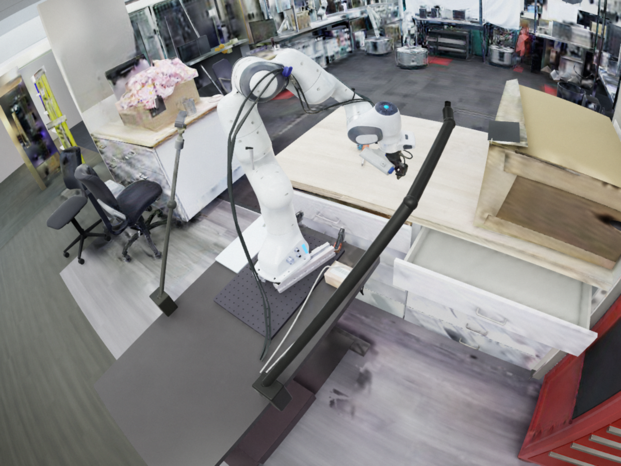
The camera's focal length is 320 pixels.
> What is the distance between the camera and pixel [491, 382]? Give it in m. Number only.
1.39
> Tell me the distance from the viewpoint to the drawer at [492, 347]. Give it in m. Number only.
1.35
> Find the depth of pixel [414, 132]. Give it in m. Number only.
1.60
